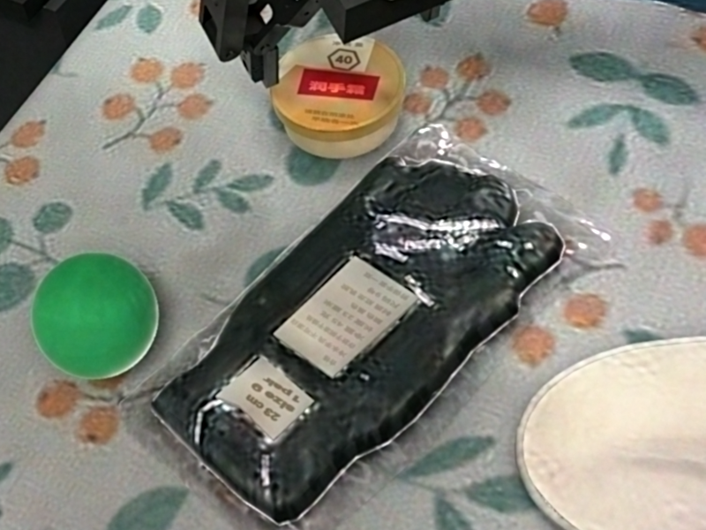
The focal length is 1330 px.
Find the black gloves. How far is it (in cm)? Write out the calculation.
Location: (484, 265)
Opposite edges: (290, 244), (452, 418)
Size in pixels = sqrt((452 - 290)^2 + (418 - 244)^2) = 238 px
True size: about 12.1 cm
Depth = focal length * true size / size in pixels = 1330 * 12.1 / 238 = 67.6 cm
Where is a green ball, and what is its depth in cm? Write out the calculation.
Location: (109, 308)
Opposite edges: (94, 251), (94, 378)
Size in pixels = 378 - 251 = 127 px
True size: about 6.1 cm
Depth = focal length * true size / size in pixels = 1330 * 6.1 / 127 = 63.9 cm
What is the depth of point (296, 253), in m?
0.671
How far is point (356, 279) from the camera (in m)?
0.653
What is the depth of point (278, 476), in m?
0.593
